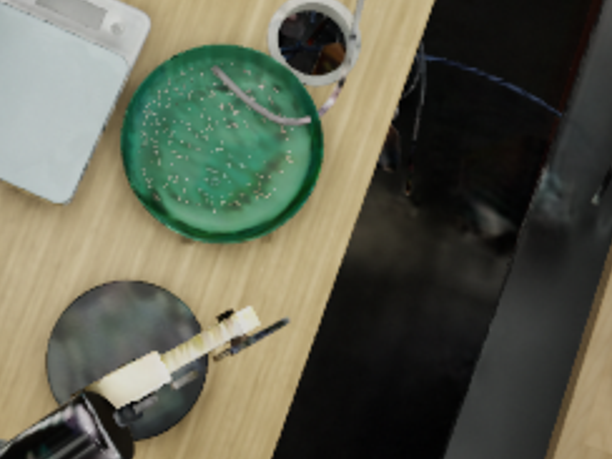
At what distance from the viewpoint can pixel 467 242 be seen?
94.81 inches

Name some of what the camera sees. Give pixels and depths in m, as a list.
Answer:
- green plate [219,171]: 1.613 m
- white kitchen scale [26,38]: 1.577 m

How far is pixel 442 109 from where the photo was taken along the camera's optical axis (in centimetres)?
242.6

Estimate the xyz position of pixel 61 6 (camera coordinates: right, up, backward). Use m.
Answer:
(-0.229, 0.209, -1.595)

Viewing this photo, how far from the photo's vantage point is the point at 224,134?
1618 millimetres

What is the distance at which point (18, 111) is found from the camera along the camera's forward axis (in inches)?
61.75

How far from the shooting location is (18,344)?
156.9 cm

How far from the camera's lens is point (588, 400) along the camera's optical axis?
173.4 centimetres

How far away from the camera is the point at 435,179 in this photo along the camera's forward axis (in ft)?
7.91

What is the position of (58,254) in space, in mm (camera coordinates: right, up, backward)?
(-228, -23, -1584)

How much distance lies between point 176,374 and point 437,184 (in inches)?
35.93

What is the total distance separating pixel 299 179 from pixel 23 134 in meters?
0.26

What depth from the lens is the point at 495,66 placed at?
2.45 metres
